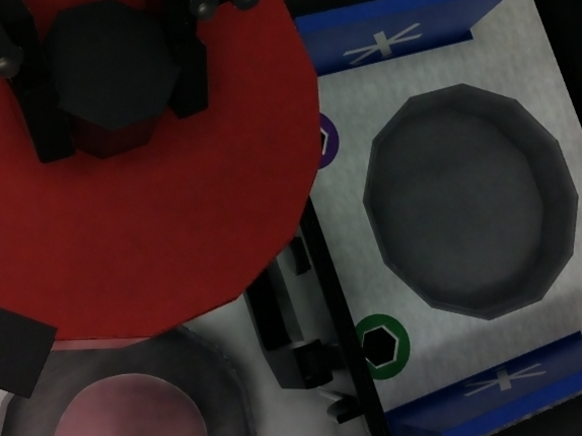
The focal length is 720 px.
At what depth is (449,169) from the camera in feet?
1.38

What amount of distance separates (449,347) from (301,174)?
21.4cm

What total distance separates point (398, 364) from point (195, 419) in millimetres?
107

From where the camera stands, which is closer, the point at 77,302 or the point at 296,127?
the point at 77,302

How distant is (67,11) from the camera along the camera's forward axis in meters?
0.15

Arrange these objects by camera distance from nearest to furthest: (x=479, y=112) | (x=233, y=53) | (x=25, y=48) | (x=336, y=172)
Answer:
(x=25, y=48)
(x=233, y=53)
(x=336, y=172)
(x=479, y=112)

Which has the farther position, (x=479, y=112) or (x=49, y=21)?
(x=479, y=112)

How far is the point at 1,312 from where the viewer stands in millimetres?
158

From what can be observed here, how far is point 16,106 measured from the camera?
151mm

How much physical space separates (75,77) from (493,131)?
329 mm

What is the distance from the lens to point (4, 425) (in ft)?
1.12

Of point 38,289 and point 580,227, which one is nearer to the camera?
point 38,289

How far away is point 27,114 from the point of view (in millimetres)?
146

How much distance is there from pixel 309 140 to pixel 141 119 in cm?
5.3

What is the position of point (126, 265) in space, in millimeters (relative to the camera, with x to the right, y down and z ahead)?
(-39, 11, 169)

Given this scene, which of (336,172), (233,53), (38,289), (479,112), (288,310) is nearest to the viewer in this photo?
(38,289)

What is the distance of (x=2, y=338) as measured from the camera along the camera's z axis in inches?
6.18

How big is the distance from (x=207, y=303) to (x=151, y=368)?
21.0 centimetres

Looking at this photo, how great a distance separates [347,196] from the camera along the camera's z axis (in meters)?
0.37

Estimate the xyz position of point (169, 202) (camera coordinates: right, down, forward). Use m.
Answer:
(-0.030, -0.004, 0.175)

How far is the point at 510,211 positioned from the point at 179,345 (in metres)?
0.21

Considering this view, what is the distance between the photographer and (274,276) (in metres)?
0.40

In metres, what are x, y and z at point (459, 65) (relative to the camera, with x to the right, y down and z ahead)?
(0.095, -0.086, 0.402)
